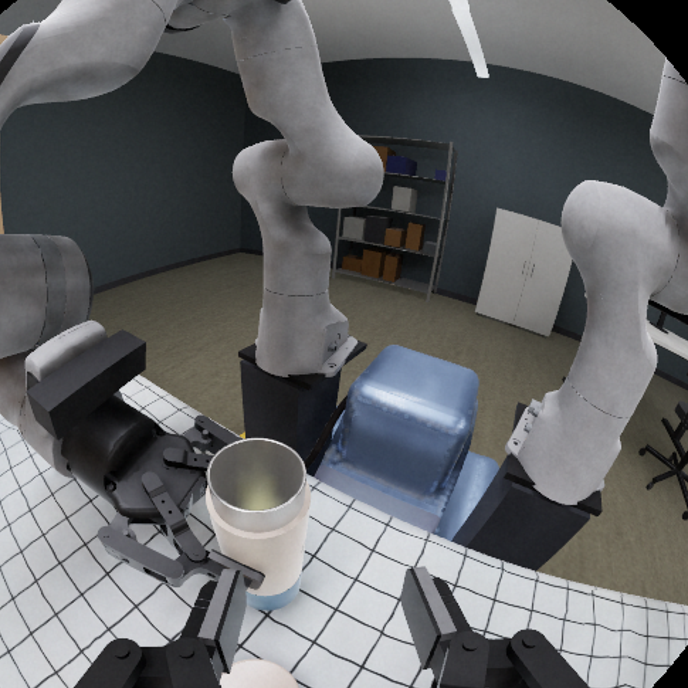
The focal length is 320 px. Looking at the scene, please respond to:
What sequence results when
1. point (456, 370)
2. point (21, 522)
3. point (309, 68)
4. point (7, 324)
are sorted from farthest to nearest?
point (456, 370) → point (309, 68) → point (21, 522) → point (7, 324)

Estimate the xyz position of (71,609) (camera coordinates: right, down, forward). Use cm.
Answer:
(-24.0, 23.9, 14.1)

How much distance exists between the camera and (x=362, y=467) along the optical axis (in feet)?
1.80

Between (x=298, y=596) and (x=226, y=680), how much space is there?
0.348 feet

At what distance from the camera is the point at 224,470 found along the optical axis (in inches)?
6.85

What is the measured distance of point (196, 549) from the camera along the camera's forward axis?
15.1 centimetres

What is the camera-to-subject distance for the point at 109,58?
12.6 cm

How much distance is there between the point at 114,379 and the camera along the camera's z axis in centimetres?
17.2

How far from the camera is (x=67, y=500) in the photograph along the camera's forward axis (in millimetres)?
244

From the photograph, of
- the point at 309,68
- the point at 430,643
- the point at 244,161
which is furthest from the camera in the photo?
the point at 244,161

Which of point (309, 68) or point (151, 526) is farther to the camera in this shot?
point (309, 68)

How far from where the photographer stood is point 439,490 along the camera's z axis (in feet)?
1.65

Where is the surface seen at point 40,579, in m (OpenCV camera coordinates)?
(-0.292, 0.229, 0.149)

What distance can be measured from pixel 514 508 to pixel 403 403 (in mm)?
234

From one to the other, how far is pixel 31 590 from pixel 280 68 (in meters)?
0.64

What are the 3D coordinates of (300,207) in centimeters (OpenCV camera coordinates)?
(-6.8, -22.4, 49.6)

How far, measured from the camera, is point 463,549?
0.28 m

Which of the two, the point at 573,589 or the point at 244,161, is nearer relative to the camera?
the point at 573,589

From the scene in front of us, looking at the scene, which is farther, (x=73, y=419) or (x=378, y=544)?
(x=378, y=544)

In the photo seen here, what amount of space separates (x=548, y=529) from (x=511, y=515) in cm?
6.7

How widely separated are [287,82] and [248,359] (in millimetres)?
462

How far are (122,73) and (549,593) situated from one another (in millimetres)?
630

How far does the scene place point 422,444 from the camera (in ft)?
1.56
